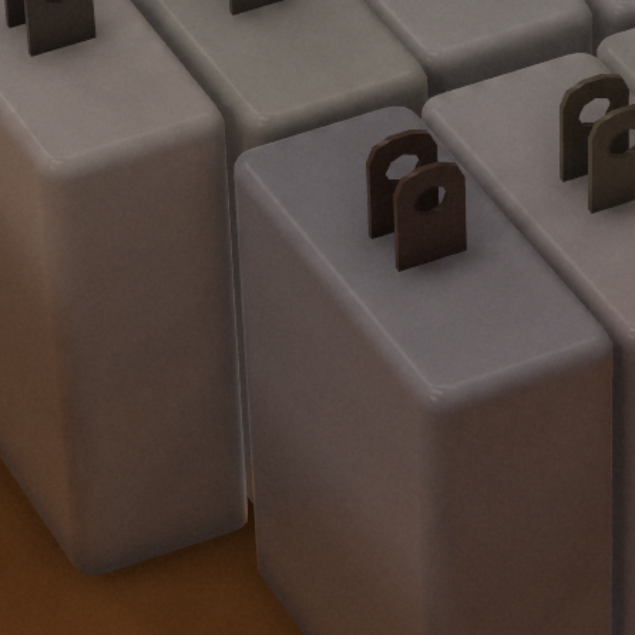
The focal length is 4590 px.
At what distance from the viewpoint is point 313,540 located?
1.742 feet

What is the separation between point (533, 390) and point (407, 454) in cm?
1.6

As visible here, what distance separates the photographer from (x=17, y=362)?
553mm

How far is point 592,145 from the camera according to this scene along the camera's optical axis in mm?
502

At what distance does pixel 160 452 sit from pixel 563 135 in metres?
0.07

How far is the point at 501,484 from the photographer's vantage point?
1.617 ft

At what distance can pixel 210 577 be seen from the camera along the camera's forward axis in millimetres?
554

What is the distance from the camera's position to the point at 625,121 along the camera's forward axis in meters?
0.50

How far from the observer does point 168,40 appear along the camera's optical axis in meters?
0.54

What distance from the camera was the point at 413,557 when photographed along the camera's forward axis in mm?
501

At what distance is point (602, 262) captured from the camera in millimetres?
500

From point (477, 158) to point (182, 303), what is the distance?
4.3 cm

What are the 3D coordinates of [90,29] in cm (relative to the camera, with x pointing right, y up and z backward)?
(-2.7, 3.4, -53.7)

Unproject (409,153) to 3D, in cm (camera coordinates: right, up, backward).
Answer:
(1.0, 1.8, -50.0)

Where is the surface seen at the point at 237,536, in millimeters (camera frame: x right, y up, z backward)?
(-10, -27, -560)

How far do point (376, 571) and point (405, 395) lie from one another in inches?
1.30
